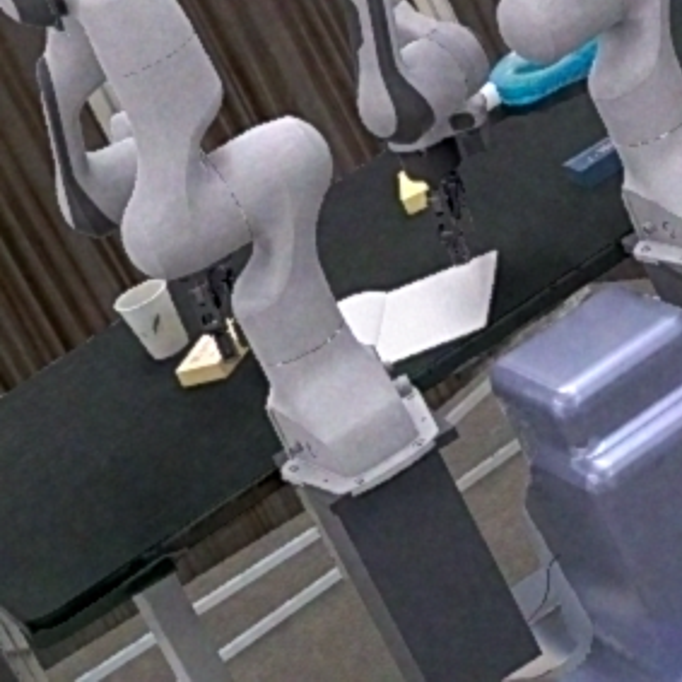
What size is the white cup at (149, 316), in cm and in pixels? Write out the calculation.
True size ≈ 10.4 cm
Edges: (137, 287), (165, 356)
Apparent size = √((165 - 137)² + (356 - 287)²) = 74 px
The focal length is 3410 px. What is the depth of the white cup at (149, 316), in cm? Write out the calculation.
Depth = focal length · true size / apparent size = 3410 · 10.4 / 74 = 479.2 cm
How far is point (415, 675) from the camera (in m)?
4.059
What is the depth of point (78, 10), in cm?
379.9
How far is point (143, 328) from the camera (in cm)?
446.4
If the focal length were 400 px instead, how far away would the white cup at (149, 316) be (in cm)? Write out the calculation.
Depth = focal length · true size / apparent size = 400 · 10.4 / 74 = 56.2 cm
